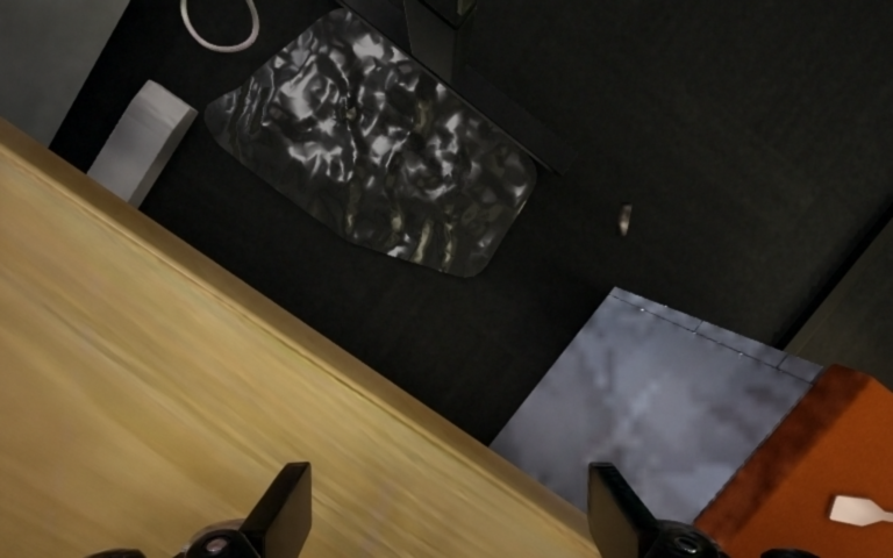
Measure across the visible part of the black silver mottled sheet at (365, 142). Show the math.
Actual size ≈ 54.4 cm
Endpoints: (265, 63), (497, 247)
Size in the image = √((497 − 265)² + (247 − 63)²) = 296 px
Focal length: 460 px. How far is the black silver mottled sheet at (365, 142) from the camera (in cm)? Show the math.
Depth = focal length × actual size ÷ size in the image = 460 × 54.4 ÷ 296 = 84.5 cm
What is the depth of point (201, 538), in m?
0.10
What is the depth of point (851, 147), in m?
0.89
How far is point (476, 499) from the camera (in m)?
0.20
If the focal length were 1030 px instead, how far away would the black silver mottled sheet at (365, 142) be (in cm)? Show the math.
Depth = focal length × actual size ÷ size in the image = 1030 × 54.4 ÷ 296 = 189.3 cm
